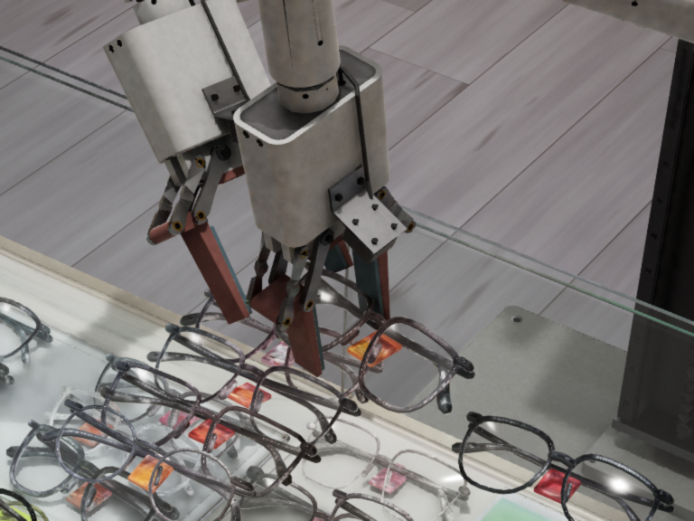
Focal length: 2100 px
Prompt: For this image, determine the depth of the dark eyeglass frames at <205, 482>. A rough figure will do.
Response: About 1.3 meters

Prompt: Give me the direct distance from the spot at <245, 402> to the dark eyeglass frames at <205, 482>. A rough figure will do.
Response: About 0.1 meters

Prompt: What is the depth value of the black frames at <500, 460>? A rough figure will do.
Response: About 1.3 meters

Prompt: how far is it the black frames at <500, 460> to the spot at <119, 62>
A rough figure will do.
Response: About 0.3 meters

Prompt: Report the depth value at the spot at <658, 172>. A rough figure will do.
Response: About 1.9 meters

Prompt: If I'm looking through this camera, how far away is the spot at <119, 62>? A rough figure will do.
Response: About 1.3 meters

